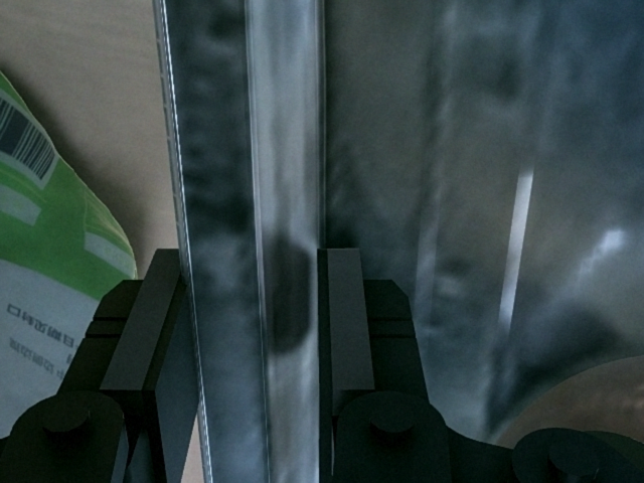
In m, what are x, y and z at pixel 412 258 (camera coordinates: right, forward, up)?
(0.015, 0.132, -0.003)

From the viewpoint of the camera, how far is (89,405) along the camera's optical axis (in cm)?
8.8

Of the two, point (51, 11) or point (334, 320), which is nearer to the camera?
point (334, 320)

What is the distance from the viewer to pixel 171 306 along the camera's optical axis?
0.351ft

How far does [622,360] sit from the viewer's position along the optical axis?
0.478 ft

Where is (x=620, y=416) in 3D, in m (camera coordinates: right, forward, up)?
(0.049, 0.127, -0.029)

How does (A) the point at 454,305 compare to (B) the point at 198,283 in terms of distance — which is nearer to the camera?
(B) the point at 198,283

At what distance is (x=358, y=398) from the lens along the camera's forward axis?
8.9 cm

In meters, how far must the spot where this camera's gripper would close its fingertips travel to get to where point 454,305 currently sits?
0.037

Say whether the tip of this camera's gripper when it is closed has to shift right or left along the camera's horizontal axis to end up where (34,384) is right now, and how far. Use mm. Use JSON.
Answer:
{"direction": "left", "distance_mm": 76}

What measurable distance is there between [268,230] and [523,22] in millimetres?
49

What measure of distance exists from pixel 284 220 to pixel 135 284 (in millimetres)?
26

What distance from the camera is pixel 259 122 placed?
0.101 metres

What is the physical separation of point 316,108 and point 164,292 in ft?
0.114

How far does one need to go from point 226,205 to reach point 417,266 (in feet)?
0.136

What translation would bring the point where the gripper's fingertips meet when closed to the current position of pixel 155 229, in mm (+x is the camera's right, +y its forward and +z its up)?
(-56, 186, 17)

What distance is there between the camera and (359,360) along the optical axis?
0.096m

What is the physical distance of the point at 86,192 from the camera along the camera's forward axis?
0.281 meters

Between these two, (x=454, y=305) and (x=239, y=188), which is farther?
(x=454, y=305)

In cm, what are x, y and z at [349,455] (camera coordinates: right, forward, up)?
(0.3, 8.1, -2.2)

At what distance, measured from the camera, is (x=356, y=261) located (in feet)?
0.386

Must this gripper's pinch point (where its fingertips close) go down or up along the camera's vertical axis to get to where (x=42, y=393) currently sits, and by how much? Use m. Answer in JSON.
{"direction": "down", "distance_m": 0.033}

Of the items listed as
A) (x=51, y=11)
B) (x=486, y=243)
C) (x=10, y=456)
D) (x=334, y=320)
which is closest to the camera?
(x=10, y=456)

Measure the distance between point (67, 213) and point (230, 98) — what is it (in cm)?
18.4

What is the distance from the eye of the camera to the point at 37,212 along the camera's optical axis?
25.8 centimetres

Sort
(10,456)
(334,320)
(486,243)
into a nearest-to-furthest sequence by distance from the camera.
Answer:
(10,456) → (334,320) → (486,243)

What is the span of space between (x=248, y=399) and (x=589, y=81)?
2.89 inches
